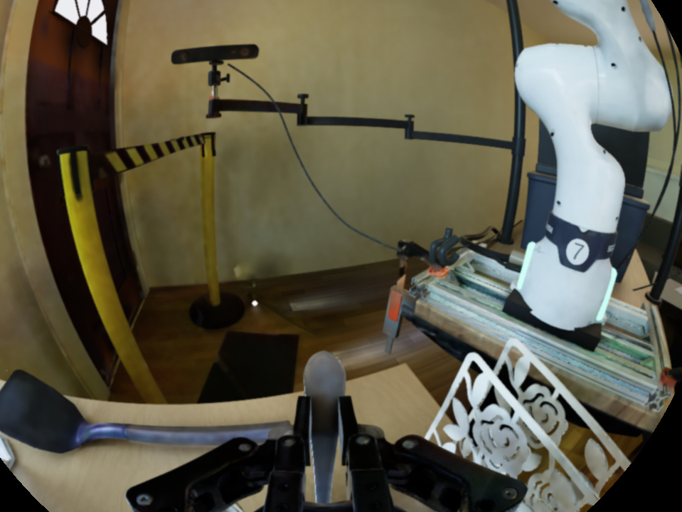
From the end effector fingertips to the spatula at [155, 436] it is 17.4 centimetres.
